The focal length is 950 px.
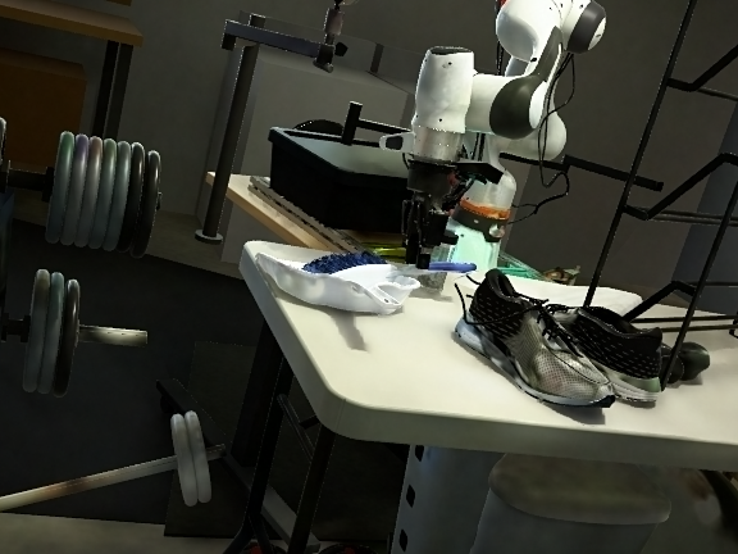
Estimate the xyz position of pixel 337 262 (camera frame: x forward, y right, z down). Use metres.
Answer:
(1.508, -0.050, -0.023)

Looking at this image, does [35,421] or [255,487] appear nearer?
[255,487]

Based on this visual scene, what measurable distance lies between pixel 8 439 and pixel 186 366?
791 millimetres

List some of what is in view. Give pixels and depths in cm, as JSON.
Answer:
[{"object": "white dustpan", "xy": [292, 276], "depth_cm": 141.0}, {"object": "shoe", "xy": [493, 332], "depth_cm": 139.0}]

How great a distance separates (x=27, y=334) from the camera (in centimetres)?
118.4

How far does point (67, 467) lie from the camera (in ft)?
7.881

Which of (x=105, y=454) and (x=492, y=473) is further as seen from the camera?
(x=105, y=454)

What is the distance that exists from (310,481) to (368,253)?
796 millimetres

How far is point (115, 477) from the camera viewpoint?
5.266 feet

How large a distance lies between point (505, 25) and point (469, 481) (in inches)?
33.71

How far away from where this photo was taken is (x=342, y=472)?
2738 millimetres

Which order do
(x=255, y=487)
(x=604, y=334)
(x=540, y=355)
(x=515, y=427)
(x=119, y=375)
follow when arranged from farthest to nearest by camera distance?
(x=119, y=375) → (x=255, y=487) → (x=604, y=334) → (x=540, y=355) → (x=515, y=427)

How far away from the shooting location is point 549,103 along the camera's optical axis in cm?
200.4

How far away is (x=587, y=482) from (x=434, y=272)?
1.601 feet

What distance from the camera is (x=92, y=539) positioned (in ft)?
7.079

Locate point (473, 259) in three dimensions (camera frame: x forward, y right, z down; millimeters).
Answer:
(2162, 237, -39)

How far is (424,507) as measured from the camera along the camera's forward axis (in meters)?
1.919

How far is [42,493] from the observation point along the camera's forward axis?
5.135ft
